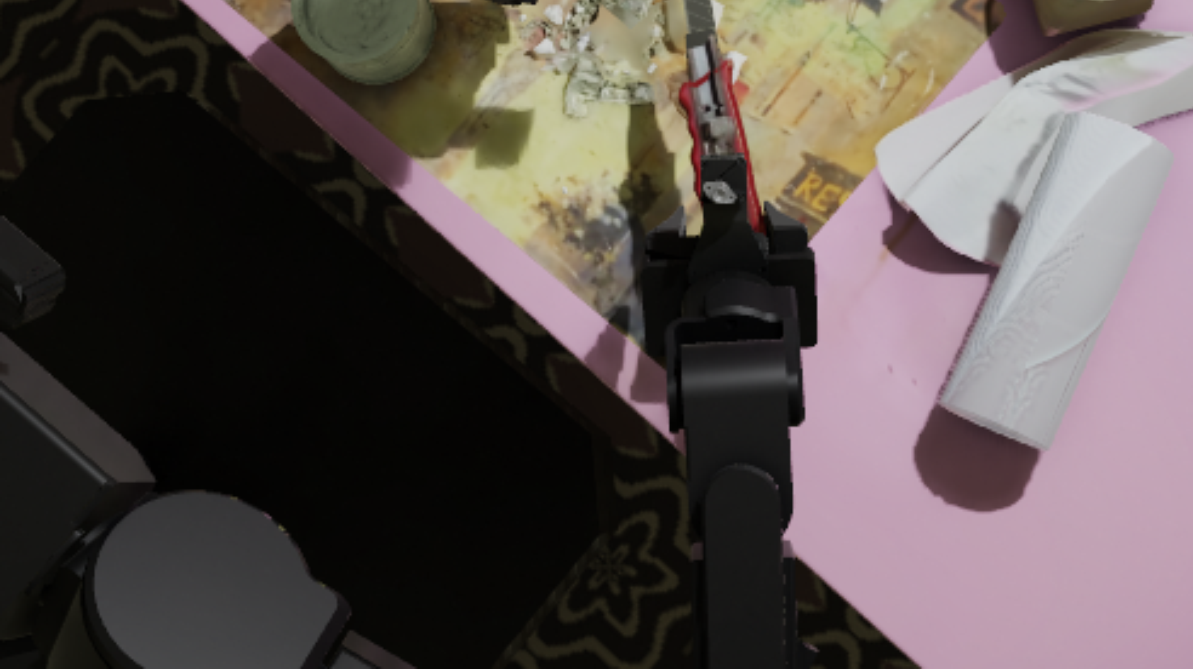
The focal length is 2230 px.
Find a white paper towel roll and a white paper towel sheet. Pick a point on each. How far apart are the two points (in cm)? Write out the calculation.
White paper towel roll: pixel (1109, 175), depth ≈ 140.6 cm
White paper towel sheet: pixel (995, 146), depth ≈ 144.1 cm
Difference across the image ≈ 7.1 cm
Depth difference = 144.1 − 140.6 = 3.5 cm
Total distance = √(difference across the image² + depth difference²) = √(7.1² + 3.5²) = 7.9 cm
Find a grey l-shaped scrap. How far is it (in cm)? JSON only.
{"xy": [580, 95], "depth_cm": 149.2}
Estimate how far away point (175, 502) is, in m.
1.189
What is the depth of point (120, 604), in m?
1.139
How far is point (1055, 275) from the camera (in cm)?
139.6
